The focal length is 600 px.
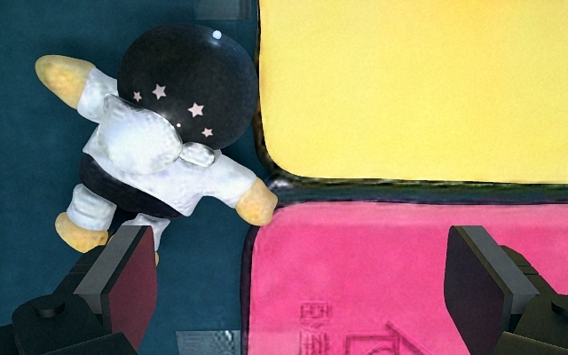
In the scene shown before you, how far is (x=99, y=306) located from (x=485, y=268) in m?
0.07

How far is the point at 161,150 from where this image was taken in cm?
36.2

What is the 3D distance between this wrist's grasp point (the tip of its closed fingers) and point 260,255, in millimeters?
317

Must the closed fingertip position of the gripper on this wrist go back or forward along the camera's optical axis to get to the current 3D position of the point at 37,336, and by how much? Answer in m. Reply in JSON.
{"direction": "back", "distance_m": 0.055}

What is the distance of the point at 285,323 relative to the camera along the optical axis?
0.48 metres

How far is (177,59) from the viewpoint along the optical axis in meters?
0.35

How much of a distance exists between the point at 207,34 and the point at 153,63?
0.04 meters

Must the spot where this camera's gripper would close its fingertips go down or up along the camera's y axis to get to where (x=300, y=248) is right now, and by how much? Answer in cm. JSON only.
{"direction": "down", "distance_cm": 3.4}

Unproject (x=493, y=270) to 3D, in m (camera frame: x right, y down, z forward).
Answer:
(0.041, 0.018, 0.119)

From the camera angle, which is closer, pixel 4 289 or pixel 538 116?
pixel 538 116

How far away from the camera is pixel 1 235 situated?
0.46 metres

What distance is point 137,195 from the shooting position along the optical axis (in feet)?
1.33

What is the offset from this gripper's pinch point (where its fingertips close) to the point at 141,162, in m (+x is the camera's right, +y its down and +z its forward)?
(-0.090, -0.029, 0.214)

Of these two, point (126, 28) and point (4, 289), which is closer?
point (126, 28)

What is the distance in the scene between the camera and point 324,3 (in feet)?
1.34

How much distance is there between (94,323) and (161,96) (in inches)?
10.57

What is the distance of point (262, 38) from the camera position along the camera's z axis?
0.42 meters

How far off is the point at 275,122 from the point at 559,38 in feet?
0.68

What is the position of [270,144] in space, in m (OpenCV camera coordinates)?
(-0.010, -0.024, 0.437)

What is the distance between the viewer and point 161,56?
35.5cm

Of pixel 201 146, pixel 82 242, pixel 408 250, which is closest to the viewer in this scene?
pixel 201 146

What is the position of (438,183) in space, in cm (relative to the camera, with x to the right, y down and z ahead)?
(11.5, 0.4, 44.6)

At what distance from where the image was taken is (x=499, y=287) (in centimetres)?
11.2

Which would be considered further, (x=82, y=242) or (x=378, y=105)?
(x=378, y=105)

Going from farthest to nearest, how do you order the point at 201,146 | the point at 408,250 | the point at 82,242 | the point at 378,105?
the point at 408,250 > the point at 378,105 > the point at 82,242 > the point at 201,146

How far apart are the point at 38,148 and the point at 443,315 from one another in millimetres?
336

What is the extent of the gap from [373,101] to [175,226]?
0.18 m
